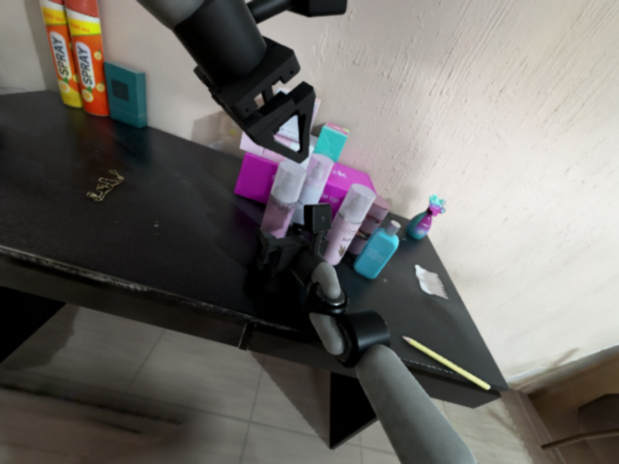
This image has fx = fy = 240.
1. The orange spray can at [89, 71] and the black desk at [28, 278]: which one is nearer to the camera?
the black desk
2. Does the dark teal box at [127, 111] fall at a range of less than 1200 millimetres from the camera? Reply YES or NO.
YES
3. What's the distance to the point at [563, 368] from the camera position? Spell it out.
one thousand three hundred seven millimetres
